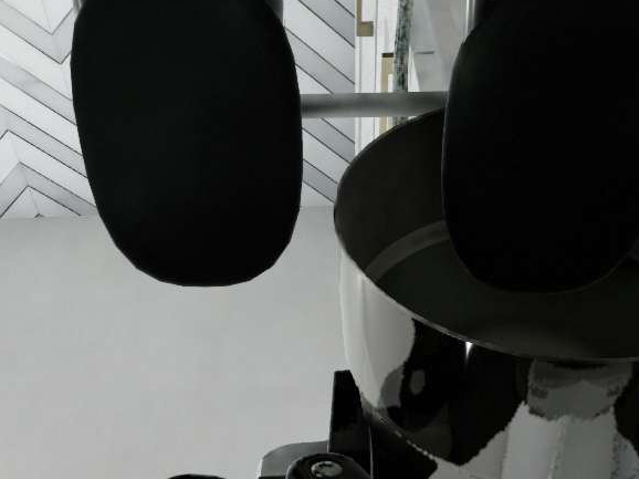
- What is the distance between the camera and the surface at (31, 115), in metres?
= 1.695
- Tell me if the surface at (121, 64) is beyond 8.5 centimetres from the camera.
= yes
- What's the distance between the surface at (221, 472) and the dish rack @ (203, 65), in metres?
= 1.338
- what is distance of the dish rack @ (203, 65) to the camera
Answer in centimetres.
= 12.5
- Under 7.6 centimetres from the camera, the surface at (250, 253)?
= no
